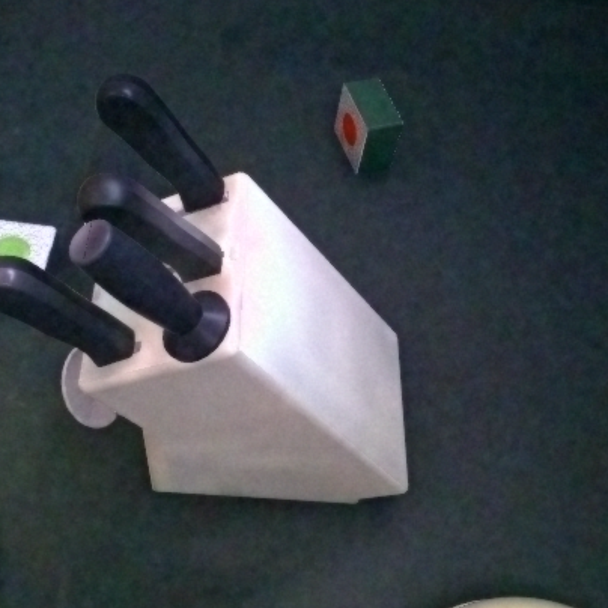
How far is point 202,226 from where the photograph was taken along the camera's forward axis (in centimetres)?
27.3

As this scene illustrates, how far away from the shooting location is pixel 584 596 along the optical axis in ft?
1.156

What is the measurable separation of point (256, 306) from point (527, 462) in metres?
0.183

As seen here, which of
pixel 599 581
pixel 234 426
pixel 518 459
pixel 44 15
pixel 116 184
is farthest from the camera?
pixel 44 15

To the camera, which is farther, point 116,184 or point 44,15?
point 44,15

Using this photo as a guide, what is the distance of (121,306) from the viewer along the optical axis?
273 mm

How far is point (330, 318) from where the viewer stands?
313 millimetres

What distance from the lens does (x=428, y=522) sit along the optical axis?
361mm

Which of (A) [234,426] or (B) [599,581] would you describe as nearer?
(A) [234,426]

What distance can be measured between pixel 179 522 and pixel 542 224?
0.836ft

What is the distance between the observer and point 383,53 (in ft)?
1.692

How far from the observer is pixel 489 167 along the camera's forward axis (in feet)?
1.556

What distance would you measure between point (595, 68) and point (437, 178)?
0.153m

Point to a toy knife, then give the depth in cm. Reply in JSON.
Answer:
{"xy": [122, 109], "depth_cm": 24.0}

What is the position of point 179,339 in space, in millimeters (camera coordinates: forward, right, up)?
(244, -37, -11)

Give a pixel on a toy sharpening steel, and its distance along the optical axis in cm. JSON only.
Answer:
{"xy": [137, 276], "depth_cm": 21.8}

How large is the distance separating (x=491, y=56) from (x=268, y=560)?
13.80 inches

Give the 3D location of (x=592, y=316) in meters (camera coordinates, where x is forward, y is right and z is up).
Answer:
(0.428, 0.149, -0.006)

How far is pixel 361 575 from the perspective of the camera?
0.345 metres
